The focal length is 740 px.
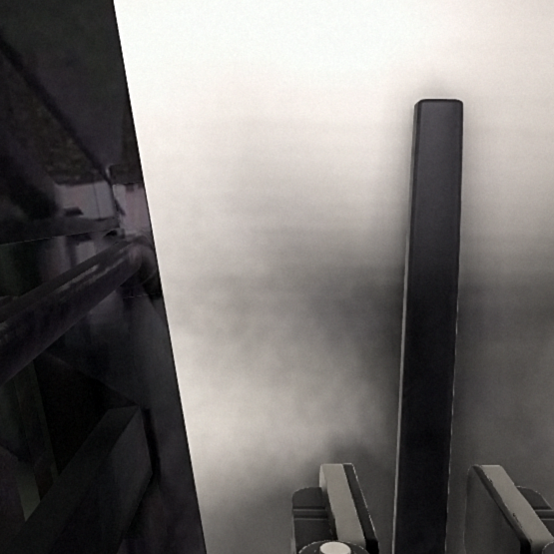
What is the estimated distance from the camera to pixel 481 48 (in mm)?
168

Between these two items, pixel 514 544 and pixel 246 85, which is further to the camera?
pixel 246 85

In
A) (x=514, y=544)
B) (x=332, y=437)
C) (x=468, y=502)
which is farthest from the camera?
(x=332, y=437)

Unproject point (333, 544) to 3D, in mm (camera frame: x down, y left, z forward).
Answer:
(44, -9, 119)

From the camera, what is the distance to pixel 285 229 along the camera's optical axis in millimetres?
175

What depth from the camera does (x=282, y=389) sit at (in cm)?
18.1

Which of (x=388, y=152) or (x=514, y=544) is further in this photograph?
(x=388, y=152)

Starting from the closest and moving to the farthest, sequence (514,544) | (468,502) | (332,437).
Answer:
(514,544) < (468,502) < (332,437)

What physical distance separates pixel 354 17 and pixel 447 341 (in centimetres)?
7.6

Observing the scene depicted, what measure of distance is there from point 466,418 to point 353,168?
0.068 metres

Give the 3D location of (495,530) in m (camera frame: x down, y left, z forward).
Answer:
(0.049, -0.042, 0.139)

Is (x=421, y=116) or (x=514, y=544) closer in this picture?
(x=514, y=544)

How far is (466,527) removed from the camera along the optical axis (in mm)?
161

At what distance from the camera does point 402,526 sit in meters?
0.175

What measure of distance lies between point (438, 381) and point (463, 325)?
16 mm

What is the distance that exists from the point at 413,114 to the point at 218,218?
0.167 ft

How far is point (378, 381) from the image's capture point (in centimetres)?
18.0

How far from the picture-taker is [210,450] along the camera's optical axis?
0.601 ft

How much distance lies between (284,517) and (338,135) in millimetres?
96

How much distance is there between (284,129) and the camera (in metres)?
0.171

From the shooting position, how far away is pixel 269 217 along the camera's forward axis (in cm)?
17.4

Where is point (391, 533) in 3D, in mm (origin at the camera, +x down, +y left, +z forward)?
(66, -30, 186)

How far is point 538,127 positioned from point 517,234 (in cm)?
2.5
